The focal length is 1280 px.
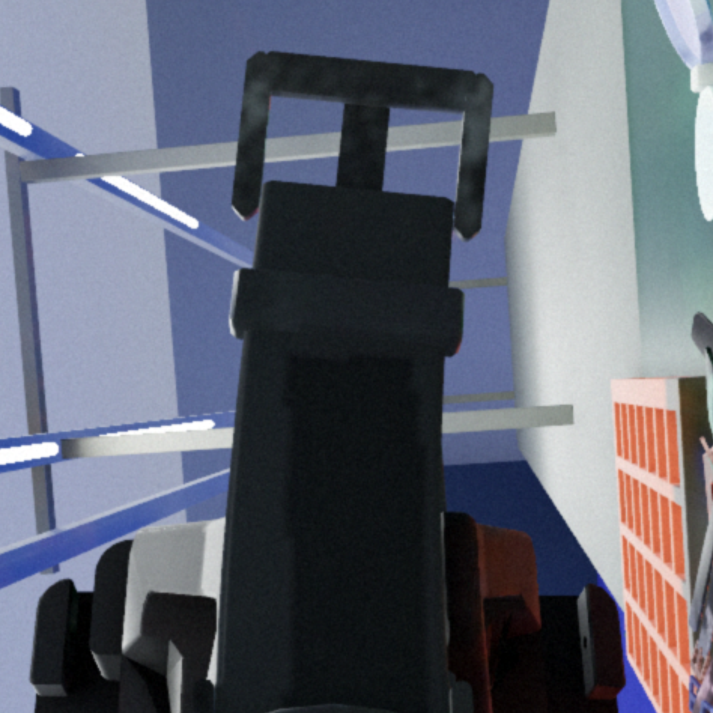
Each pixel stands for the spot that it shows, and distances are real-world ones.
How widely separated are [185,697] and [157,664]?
1.3 cm

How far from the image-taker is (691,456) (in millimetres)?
997

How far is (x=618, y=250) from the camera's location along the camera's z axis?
159.4cm

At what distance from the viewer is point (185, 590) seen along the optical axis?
16.9 cm

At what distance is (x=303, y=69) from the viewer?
0.146m

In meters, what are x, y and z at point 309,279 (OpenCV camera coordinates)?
(-0.005, -0.008, 0.138)

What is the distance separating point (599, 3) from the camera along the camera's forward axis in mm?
1659

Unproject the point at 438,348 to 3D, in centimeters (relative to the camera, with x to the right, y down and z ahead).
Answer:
(0.9, -0.1, 13.7)

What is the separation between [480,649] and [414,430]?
24 millimetres

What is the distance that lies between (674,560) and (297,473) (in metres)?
0.994

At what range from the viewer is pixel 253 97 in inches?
5.71

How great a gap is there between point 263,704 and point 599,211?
68.17 inches

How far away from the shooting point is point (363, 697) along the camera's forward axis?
0.121 m

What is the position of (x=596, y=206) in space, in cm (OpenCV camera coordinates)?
(33.8, -20.9, 183.9)

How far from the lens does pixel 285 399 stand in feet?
0.438

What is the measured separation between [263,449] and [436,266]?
0.091ft

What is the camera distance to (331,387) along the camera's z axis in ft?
0.441
